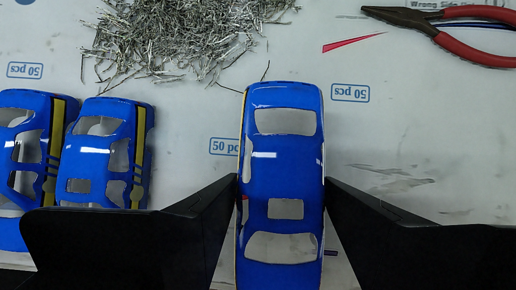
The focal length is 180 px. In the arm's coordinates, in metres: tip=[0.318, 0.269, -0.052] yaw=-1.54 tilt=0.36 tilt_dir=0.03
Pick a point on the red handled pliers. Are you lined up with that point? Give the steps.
Red handled pliers: at (476, 57)
Going straight down, the gripper lands at: (271, 174)
Error right in the picture ~ 0.168 m
Error up in the picture ~ 0.106 m
Picture right, in the arm's axes = (cos(yaw), sin(yaw)) = (cos(-1.54), sin(-1.54)) = (0.031, -1.000)
Picture up, in the arm's axes = (-sin(yaw), cos(yaw)) = (1.000, 0.031)
Move = error right * picture right + error up * picture up = 0.168 * (0.031, -1.000) + 0.106 * (1.000, 0.031) = (0.111, -0.165) m
Goal = tip + move = (0.318, 0.269) + (0.111, -0.165) = (0.429, 0.104) m
Length of the move = sqrt(0.111**2 + (-0.165)**2) = 0.199 m
Lined up (within 0.02 m)? 0.199 >= 0.02, so no
